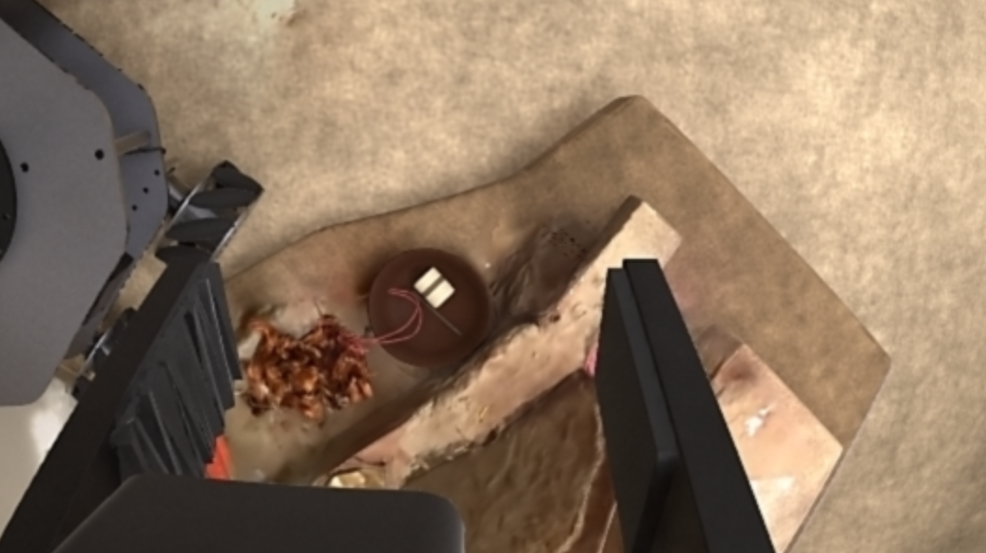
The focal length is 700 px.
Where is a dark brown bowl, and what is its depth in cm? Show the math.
Pixel: (476, 317)
Opposite edges: (367, 308), (492, 308)
Size in the image = 492 - 367 = 125 px
Actual size ~ 17.7 cm
Depth = focal length * actual size / size in the image = 700 * 17.7 / 125 = 99.1 cm
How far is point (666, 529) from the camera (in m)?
0.089
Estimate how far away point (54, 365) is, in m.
0.800
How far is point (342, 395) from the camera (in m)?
1.041
